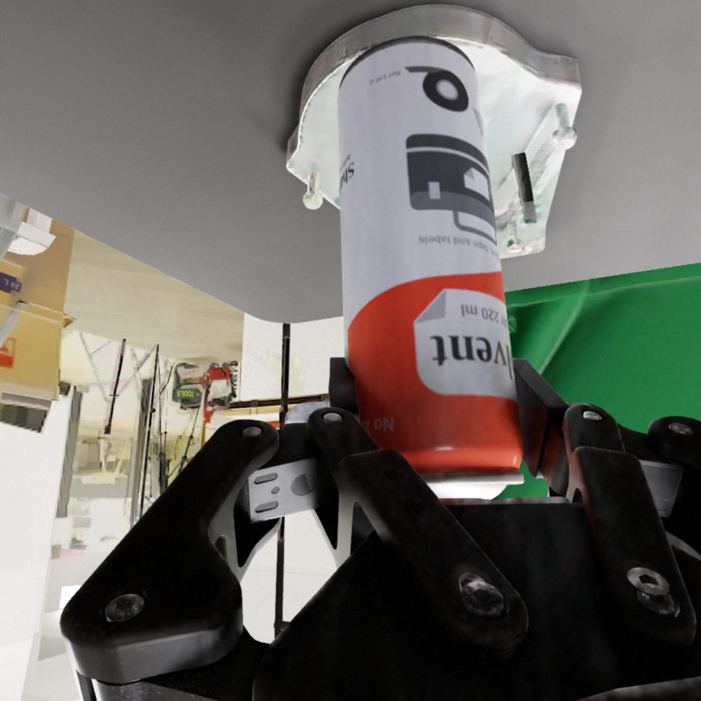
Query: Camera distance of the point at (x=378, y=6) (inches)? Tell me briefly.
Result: Around 10.1 inches.
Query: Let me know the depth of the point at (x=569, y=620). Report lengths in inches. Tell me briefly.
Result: 2.9 inches, roughly.
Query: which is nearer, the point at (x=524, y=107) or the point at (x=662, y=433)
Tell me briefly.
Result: The point at (x=662, y=433), I think.
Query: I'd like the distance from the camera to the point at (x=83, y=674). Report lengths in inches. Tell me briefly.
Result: It's roughly 2.8 inches from the lens.
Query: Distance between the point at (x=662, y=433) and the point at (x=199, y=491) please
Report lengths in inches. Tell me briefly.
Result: It's about 4.0 inches.
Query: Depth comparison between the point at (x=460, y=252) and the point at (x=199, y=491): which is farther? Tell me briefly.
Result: Probably the point at (x=460, y=252).
